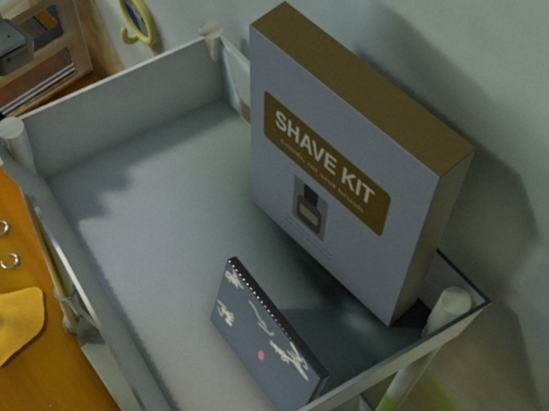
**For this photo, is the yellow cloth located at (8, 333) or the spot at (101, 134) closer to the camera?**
The spot at (101, 134) is closer to the camera.

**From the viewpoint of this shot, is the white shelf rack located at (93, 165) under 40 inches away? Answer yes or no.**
yes

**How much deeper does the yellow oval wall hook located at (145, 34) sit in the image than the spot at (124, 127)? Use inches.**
by 7.1 inches

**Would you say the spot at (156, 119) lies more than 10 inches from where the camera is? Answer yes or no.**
yes

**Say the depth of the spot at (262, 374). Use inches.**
It's roughly 19.9 inches from the lens.

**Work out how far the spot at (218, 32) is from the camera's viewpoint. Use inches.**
23.4 inches, roughly.

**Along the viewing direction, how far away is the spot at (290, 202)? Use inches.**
I'd estimate 21.4 inches.

